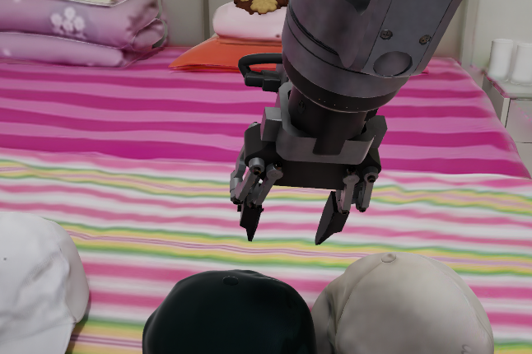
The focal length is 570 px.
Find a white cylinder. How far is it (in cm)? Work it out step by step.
Pixel: (499, 55)
Edge pixels: (497, 81), (503, 38)
Size in the image = sqrt((503 - 497)^2 + (81 - 38)^2) = 43 px
Actual size: about 15.3 cm
Distance = focal length * actual size / size in the image = 570 * 15.3 / 43 = 202.8 cm
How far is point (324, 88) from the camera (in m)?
0.291
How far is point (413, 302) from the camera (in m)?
0.529
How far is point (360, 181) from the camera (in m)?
0.392
